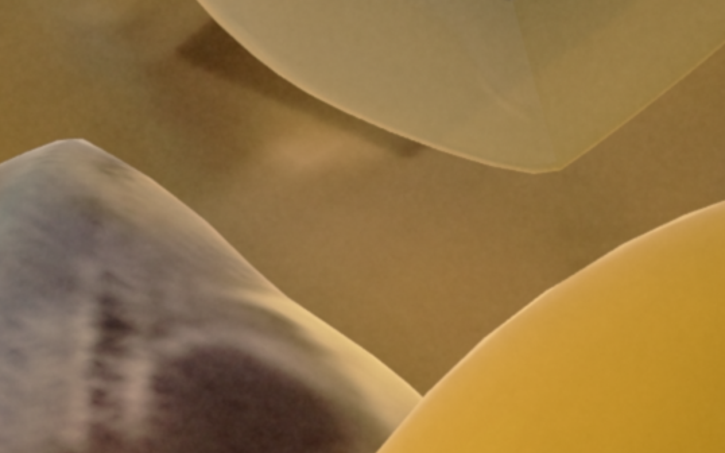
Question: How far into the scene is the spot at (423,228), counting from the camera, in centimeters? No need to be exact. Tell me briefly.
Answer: About 60 cm from the camera.

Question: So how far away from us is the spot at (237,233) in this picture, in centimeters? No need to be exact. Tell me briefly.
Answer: Somewhere near 61 cm.

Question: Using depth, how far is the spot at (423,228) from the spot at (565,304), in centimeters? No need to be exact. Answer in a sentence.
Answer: That's roughly 13 cm.

